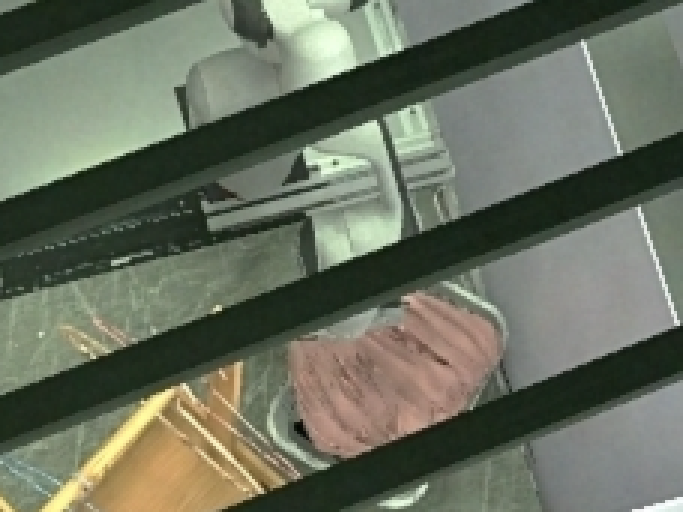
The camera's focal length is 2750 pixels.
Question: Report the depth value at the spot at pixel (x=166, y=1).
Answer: I'd estimate 2.28m.

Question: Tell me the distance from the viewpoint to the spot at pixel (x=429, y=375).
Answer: About 4.24m from the camera.

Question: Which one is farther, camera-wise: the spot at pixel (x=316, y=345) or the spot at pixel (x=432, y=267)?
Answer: The spot at pixel (x=316, y=345) lies farther out.

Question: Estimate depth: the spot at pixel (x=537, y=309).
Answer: The spot at pixel (x=537, y=309) sits about 4.17m away.

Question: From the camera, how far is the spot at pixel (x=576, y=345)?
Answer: 4.01m, roughly.

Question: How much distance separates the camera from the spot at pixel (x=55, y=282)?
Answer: Roughly 4.35m.

